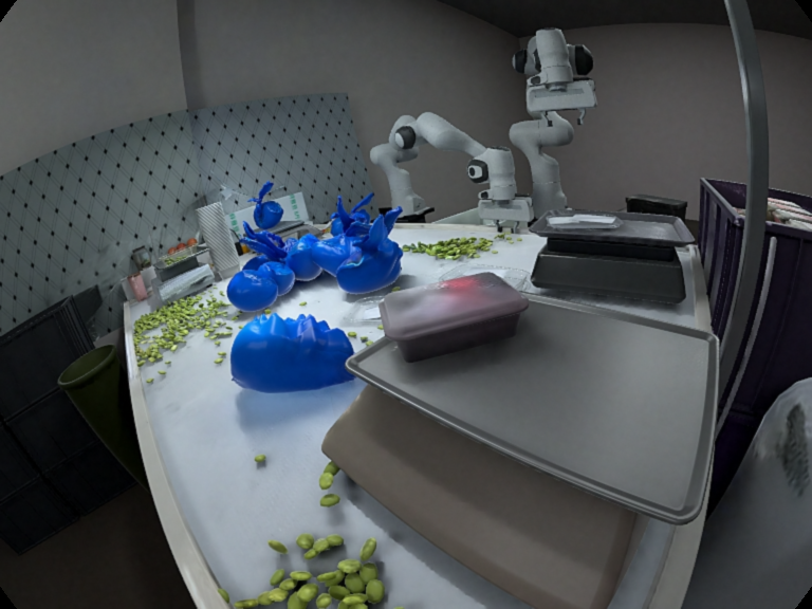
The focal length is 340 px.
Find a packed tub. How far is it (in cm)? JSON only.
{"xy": [416, 318], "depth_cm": 32.1}
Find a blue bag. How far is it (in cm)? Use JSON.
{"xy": [287, 280], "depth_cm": 89.0}
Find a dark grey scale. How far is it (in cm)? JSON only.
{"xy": [661, 272], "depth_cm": 49.8}
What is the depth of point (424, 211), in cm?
173.8
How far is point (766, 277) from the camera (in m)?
0.27
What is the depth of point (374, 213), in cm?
244.4
